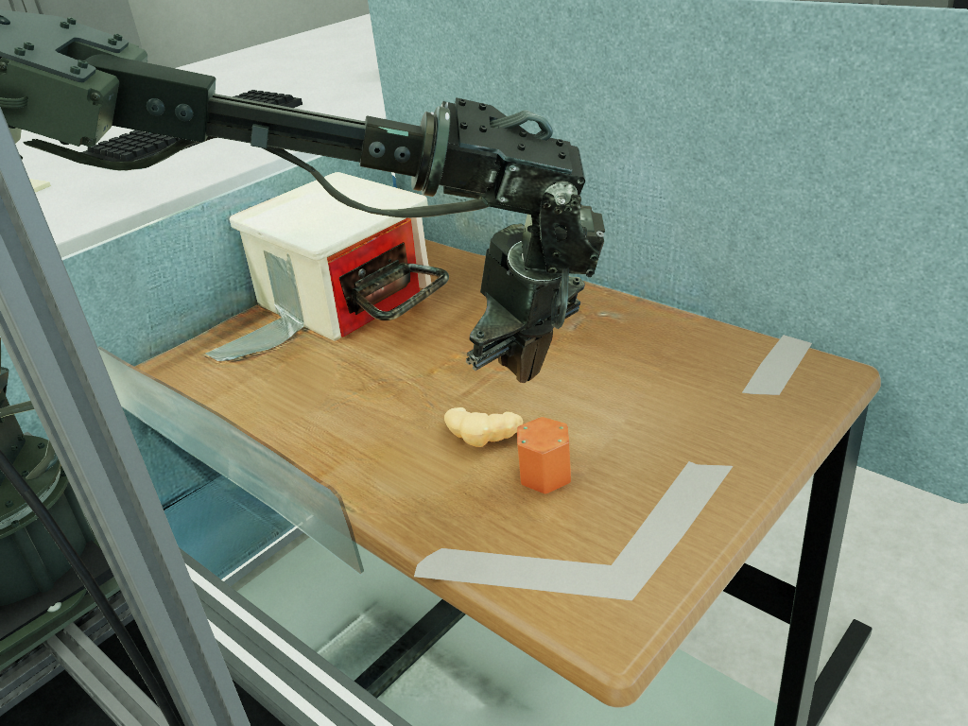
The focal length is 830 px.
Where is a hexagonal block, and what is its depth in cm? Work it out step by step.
Position in the image: (546, 455)
Edges: (541, 417), (547, 493)
Size in pixels = √((547 - 541)² + (493 - 417)²) = 76 px
Actual size ≈ 5.8 cm
Depth = focal length · actual size / size in pixels = 830 · 5.8 / 76 = 63.3 cm
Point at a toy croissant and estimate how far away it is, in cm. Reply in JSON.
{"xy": [479, 424], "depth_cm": 66.3}
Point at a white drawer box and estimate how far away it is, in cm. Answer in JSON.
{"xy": [285, 265], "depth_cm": 84.3}
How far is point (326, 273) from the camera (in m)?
0.806
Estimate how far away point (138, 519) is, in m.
0.298
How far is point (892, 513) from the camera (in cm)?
150.2
